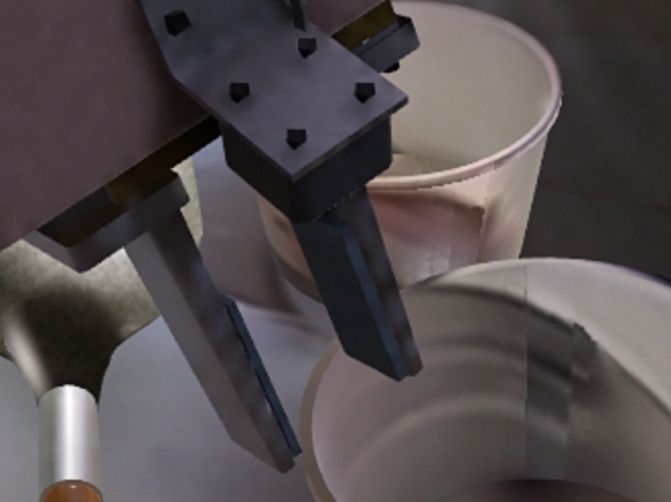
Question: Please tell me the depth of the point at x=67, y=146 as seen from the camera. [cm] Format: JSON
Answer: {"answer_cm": 30.9}

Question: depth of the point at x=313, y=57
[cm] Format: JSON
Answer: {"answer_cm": 31.4}

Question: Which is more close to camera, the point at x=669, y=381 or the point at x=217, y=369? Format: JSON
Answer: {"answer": "point at x=217, y=369"}

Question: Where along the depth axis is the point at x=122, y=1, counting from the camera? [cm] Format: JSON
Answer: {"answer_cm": 30.8}

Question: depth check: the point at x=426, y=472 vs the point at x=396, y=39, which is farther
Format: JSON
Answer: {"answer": "point at x=426, y=472"}

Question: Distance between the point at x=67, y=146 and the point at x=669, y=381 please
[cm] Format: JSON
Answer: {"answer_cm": 23.5}

